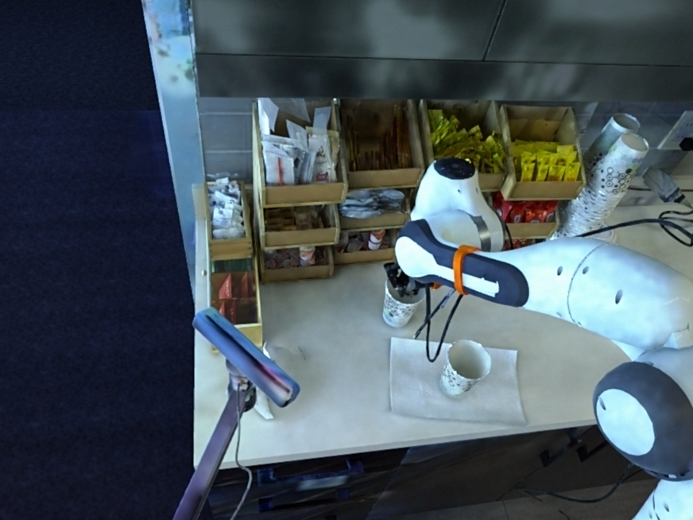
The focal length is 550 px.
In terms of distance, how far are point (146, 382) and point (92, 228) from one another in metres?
0.783

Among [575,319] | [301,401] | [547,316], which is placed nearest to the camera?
[575,319]

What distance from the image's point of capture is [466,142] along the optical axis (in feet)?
3.633

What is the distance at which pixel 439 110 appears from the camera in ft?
3.663

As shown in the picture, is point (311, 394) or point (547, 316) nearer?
point (311, 394)

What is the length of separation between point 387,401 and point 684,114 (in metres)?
0.999

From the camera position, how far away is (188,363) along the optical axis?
6.707ft

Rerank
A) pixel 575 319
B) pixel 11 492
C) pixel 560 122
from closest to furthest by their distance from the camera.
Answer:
pixel 575 319
pixel 560 122
pixel 11 492

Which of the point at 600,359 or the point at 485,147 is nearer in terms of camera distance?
the point at 485,147

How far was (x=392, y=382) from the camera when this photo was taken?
3.756 ft

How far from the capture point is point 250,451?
40.44 inches

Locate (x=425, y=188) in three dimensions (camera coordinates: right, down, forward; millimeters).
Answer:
(130, -117, 905)

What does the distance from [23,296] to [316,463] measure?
156.1 centimetres

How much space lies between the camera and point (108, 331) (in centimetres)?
208.5

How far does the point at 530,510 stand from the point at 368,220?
4.246ft

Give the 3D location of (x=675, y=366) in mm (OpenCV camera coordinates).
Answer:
(333, 107, 552)

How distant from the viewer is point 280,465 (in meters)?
1.123

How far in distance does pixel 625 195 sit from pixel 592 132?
0.301m

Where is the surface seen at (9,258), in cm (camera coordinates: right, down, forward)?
(-135.7, -0.7, 222.7)

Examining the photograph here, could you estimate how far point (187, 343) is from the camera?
82.39 inches

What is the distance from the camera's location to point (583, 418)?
115.2 cm

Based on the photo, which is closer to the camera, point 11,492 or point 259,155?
point 259,155

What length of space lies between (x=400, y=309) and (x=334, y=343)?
16.2 centimetres
